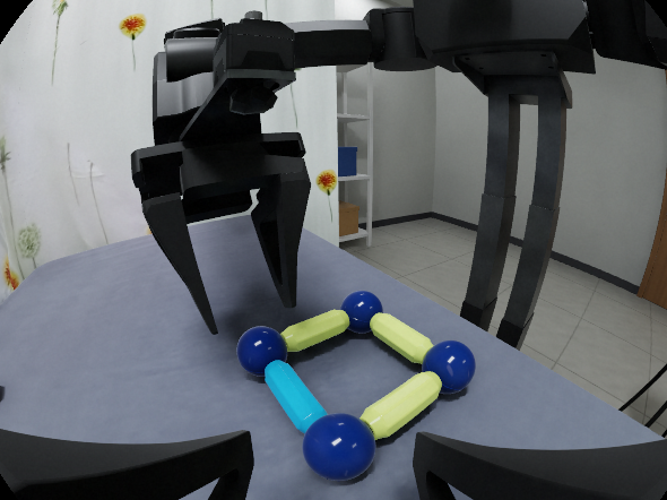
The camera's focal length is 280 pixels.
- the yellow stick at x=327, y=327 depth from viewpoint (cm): 18.9
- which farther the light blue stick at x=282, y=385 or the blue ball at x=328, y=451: light blue stick
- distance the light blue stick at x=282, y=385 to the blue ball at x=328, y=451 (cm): 5.5
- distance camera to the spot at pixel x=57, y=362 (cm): 14.7
